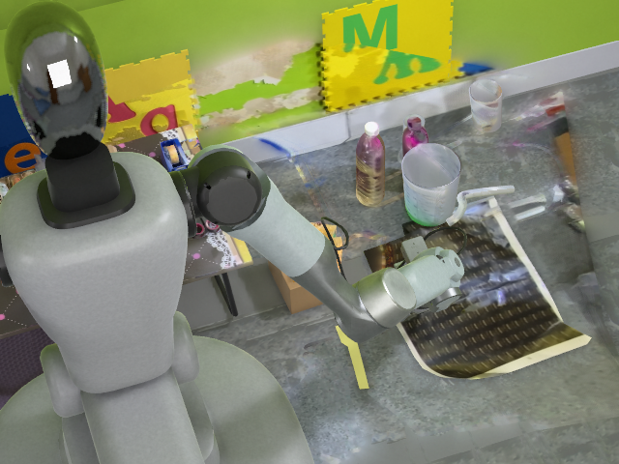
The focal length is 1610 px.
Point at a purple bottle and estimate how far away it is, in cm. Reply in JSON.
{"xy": [410, 136], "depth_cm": 337.6}
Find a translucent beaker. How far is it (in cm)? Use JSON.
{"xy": [484, 90], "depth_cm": 359.1}
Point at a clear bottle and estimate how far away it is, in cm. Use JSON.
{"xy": [374, 158], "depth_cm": 333.6}
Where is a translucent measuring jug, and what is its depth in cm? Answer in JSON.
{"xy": [423, 165], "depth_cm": 342.1}
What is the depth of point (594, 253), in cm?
335.3
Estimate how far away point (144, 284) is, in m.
2.364
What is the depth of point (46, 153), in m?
2.288
